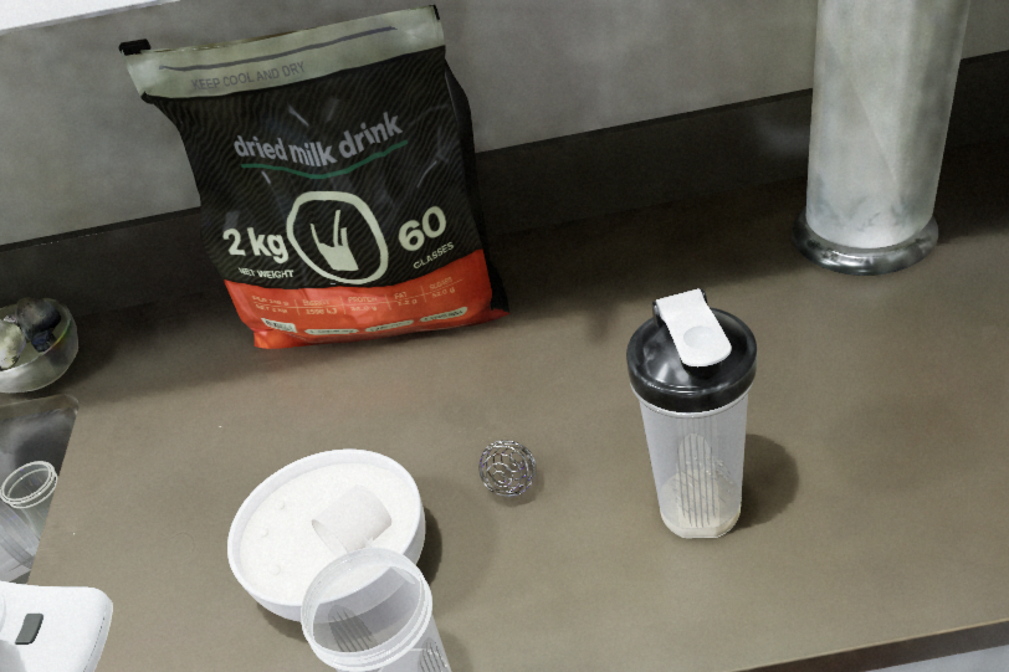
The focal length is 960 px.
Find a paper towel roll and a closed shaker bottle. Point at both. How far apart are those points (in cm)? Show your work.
Paper towel roll: at (865, 164), depth ≈ 94.0 cm
Closed shaker bottle: at (693, 463), depth ≈ 74.7 cm
Gap in the image plane ≈ 35.3 cm
Depth gap = 94.0 − 74.7 = 19.3 cm
Straight-line distance = √(gap in the image plane² + depth gap²) = √(35.3² + 19.3²) = 40.2 cm
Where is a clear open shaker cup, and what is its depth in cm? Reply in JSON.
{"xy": [388, 645], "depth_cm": 64.9}
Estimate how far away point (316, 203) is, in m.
0.916
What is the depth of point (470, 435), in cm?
94.7
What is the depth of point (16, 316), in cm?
107.1
